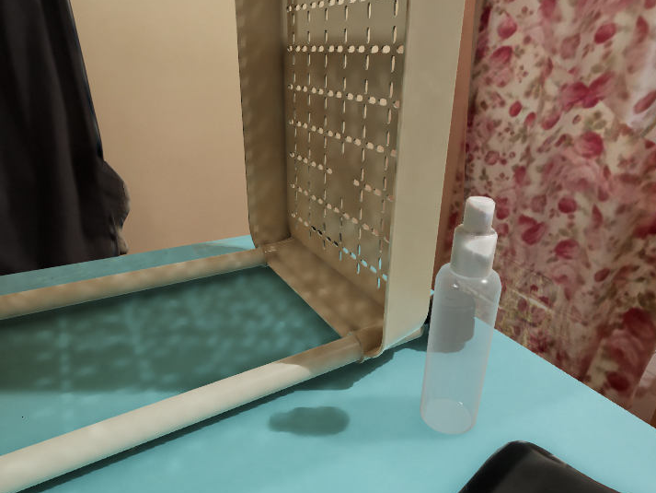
hey which is further back, the clear spray bottle at <466, 344> or the point at <168, 380> The point at <168, 380>
Estimate the distance that separates the point at <557, 305> and the clear spray bottle at <466, 344>. 105.3 centimetres
Guess how far the point at <500, 29> is from the lens. 107.9 centimetres
Between the point at <2, 182> and the point at <529, 51>, which is nearer the lens? The point at <2, 182>
Depth of the point at <15, 141> from the viewer? 72.0 centimetres
The point at <552, 68> is how far from the camera? 98.5 centimetres
Find the distance between the point at <557, 305> and the camera. 111.1 centimetres
